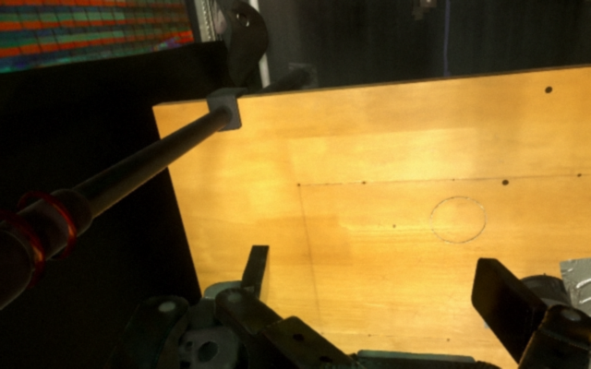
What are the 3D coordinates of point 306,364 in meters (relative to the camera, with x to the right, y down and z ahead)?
(0.002, 0.039, 0.082)

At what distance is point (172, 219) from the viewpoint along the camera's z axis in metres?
0.83

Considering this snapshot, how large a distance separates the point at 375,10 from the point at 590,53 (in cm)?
67.9

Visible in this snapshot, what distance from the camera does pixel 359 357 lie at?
0.314 feet

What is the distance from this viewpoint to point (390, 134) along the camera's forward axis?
54.3 centimetres

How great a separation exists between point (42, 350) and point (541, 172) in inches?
28.24

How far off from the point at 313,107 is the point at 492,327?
44.2 centimetres

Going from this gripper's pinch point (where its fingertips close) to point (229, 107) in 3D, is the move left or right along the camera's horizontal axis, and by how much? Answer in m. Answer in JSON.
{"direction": "left", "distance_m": 0.130}

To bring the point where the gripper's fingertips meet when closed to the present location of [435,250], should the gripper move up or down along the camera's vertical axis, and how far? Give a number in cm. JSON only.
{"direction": "down", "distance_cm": 7.0}

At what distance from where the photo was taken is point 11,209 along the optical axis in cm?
51.8

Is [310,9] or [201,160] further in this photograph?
[310,9]

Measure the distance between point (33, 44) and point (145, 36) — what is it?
1.260 ft

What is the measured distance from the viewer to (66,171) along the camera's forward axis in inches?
23.98

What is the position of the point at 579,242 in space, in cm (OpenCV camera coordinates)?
(41.1, 8.3, 54.9)

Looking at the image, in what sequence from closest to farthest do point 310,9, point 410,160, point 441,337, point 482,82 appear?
1. point 482,82
2. point 410,160
3. point 441,337
4. point 310,9

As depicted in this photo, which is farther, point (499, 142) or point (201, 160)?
point (201, 160)

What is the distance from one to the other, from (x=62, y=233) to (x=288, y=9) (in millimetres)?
1232

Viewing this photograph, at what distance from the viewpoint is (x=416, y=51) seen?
1276 mm

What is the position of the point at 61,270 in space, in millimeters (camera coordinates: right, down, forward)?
(-345, 127, 561)

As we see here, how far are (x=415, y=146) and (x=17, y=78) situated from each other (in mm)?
598

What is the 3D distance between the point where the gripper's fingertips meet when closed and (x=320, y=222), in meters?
0.45

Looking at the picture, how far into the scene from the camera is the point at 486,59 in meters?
1.24

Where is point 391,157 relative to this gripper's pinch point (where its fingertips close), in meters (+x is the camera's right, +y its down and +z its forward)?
(0.108, -0.074, 0.383)

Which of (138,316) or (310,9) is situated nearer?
(138,316)

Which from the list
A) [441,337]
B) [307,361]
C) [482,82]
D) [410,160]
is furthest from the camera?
[441,337]

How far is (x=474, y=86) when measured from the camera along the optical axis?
0.50 m

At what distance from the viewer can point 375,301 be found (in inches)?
26.06
